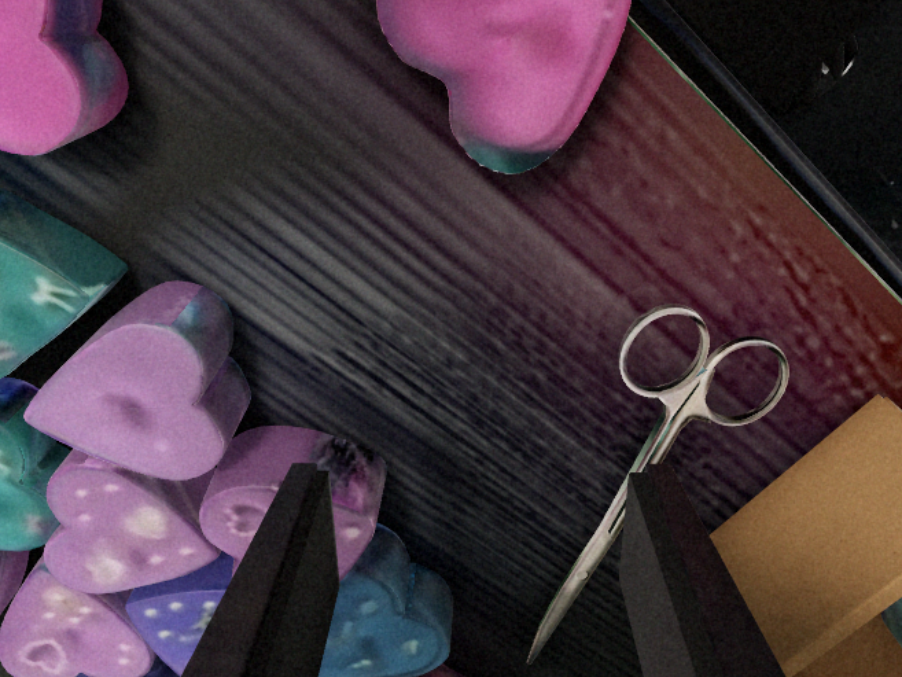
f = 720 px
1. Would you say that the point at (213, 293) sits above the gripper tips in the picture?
yes
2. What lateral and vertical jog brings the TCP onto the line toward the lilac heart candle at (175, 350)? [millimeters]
left by 64 mm; up by 15 mm
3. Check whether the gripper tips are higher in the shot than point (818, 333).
no
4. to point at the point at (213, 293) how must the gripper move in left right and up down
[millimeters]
left by 63 mm; up by 20 mm
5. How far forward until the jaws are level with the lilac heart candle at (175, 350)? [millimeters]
36 mm
